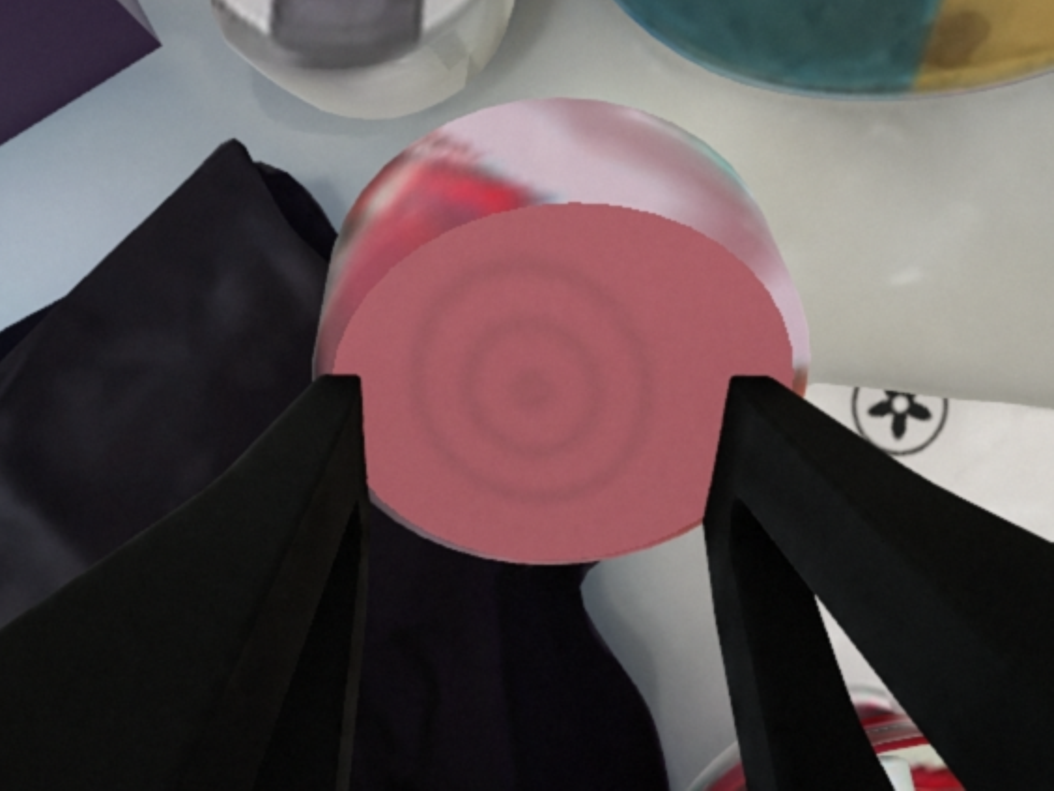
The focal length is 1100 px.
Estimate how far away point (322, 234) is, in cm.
33.3
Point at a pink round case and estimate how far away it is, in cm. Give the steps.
Pixel: (507, 427)
Edges: (452, 121), (657, 545)
Size in pixels = √((657 - 452)² + (545 - 121)²) = 471 px
True size ≈ 4.8 cm
Distance from the camera = focal length · true size / size in pixels = 1100 · 4.8 / 471 = 11.2 cm
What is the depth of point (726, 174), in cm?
10.2
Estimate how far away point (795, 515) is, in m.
0.084
